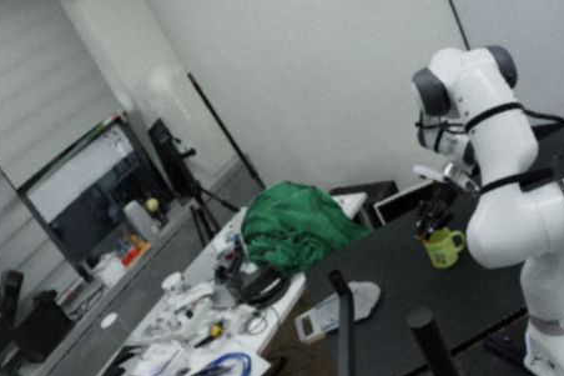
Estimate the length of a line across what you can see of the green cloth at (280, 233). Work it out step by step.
Real size: about 42.4 cm
Edge pixels: (247, 253), (334, 201)
Size in the image = sqrt((334 - 247)^2 + (253 - 201)^2) = 101 px
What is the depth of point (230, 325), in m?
1.69
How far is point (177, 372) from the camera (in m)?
1.64
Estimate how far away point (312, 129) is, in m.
2.80
